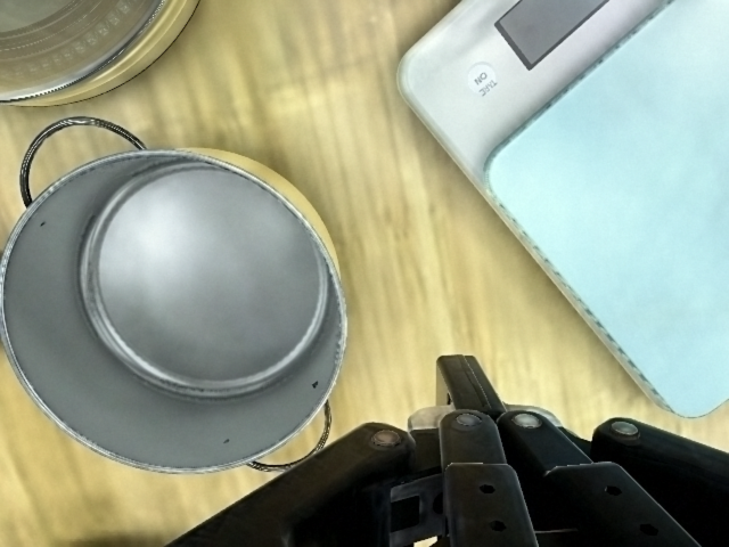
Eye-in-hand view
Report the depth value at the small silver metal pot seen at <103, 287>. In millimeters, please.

256

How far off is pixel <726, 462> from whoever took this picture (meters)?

0.107

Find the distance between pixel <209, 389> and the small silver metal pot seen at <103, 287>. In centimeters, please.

6.5

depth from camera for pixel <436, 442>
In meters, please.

0.124

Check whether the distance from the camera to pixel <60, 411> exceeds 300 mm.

no

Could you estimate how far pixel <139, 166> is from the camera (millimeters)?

239

